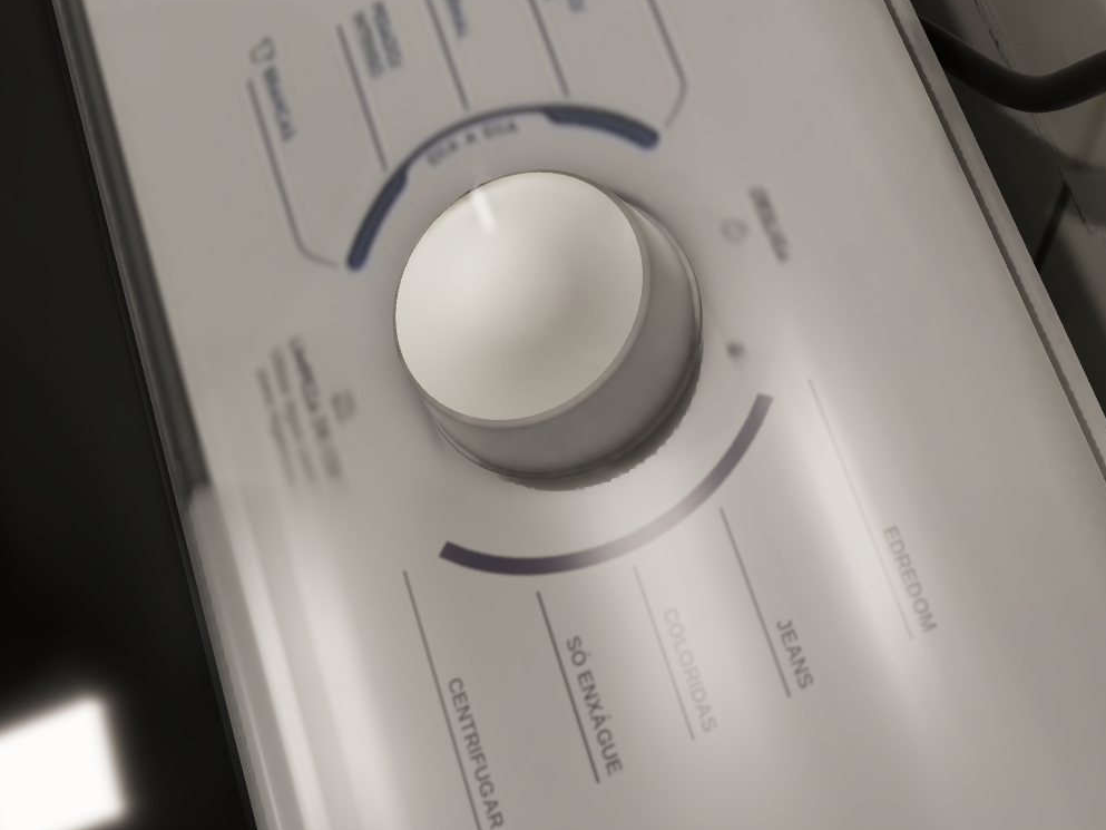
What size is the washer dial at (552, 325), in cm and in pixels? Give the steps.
True size ≈ 6.0 cm
Edge pixels: (473, 188), (626, 453)
Apparent size = √((626 - 473)² + (453 - 188)²) = 306 px
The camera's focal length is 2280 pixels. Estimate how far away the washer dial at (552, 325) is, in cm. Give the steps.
Depth = focal length · true size / apparent size = 2280 · 6.0 / 306 = 44.7 cm
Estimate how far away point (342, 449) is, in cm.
46.1
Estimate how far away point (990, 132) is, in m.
0.60
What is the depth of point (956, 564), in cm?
41.6
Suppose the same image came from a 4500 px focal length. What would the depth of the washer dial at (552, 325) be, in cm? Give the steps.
Depth = focal length · true size / apparent size = 4500 · 6.0 / 306 = 88.2 cm
